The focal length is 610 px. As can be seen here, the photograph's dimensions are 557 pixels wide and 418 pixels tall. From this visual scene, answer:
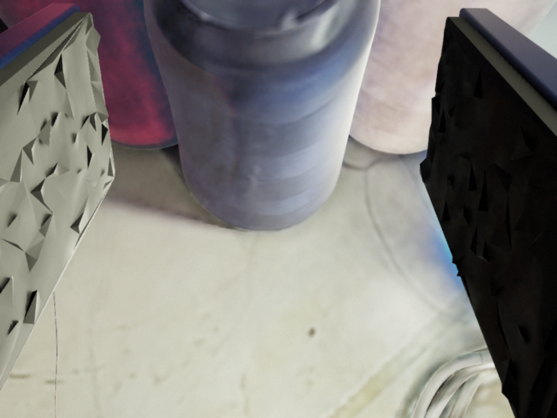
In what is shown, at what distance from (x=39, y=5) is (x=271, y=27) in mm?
55

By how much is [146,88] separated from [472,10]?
8.9 cm

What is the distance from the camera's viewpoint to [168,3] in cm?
8.5

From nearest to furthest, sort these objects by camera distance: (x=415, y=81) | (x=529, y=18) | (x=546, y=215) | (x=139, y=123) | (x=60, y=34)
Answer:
(x=546, y=215), (x=60, y=34), (x=529, y=18), (x=415, y=81), (x=139, y=123)

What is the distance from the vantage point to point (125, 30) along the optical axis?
12.5 cm

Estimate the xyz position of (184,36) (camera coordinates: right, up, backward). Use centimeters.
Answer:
(-1.3, 2.4, -8.6)

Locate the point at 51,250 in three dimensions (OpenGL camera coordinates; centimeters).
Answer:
(-2.6, -0.5, -6.9)

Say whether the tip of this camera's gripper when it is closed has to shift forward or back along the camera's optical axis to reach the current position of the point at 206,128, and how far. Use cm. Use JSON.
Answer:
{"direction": "forward", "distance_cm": 2.1}

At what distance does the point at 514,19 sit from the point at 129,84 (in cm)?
8.5

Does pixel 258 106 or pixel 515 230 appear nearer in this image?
pixel 515 230

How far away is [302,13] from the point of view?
0.08 m

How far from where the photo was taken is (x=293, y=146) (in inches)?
4.55

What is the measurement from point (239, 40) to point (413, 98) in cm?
7.6

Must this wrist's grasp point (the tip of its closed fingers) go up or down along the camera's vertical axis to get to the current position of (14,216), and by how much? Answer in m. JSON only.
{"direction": "down", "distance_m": 0.017}

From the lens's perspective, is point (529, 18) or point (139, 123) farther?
point (139, 123)

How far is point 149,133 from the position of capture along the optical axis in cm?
17.5

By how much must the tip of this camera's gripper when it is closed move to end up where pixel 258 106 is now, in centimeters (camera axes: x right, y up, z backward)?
(-0.2, 0.0, -0.6)

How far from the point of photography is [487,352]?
166 millimetres

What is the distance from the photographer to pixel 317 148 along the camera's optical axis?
0.12 metres

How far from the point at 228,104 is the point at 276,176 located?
3.8 centimetres

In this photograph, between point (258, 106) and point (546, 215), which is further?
point (258, 106)

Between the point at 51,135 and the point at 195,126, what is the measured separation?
46mm

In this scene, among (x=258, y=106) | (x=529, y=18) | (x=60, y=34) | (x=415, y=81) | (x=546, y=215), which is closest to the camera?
(x=546, y=215)

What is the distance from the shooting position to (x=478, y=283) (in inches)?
2.59

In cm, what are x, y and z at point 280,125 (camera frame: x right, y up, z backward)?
(0.0, 1.4, -10.4)

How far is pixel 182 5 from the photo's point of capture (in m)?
0.08

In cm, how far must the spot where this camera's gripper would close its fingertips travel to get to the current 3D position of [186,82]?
1.4
